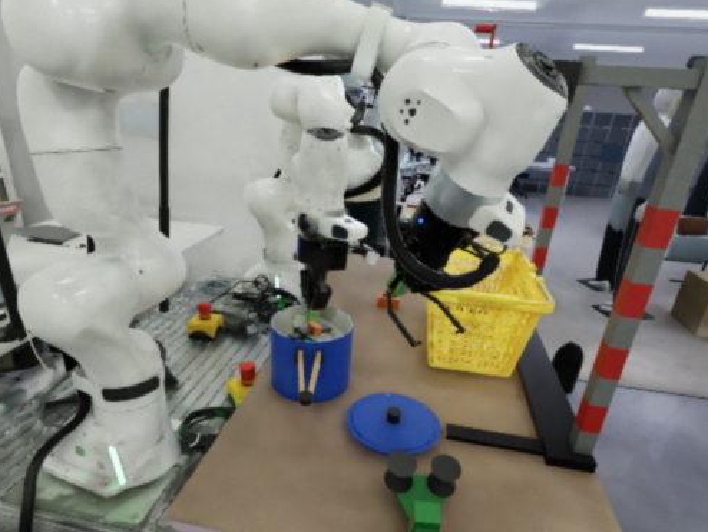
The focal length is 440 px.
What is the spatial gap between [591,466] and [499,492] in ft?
0.54

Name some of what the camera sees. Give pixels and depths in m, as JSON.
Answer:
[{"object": "green wheeled toy", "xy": [427, 495], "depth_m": 0.589}, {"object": "saucepan lid", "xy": [417, 433], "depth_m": 0.716}]

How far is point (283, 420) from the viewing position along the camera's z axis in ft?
2.45

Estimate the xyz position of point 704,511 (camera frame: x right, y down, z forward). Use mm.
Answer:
(1393, 982, 1713)

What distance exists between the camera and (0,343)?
3.090 feet

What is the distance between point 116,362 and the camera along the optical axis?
63.7 cm

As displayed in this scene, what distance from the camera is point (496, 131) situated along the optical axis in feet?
1.48

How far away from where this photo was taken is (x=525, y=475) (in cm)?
66.6

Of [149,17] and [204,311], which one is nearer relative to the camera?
[149,17]

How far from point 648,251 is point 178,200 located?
2450mm

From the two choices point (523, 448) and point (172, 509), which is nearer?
point (172, 509)

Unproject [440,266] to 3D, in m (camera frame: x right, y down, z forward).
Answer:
(0.115, 0.003, 0.595)

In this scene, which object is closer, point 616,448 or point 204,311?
point 204,311

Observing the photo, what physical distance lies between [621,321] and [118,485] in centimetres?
81.5

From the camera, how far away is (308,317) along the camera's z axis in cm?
85.6

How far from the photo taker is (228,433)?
2.317 feet

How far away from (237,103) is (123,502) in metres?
2.07

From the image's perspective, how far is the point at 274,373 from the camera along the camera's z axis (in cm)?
81.6
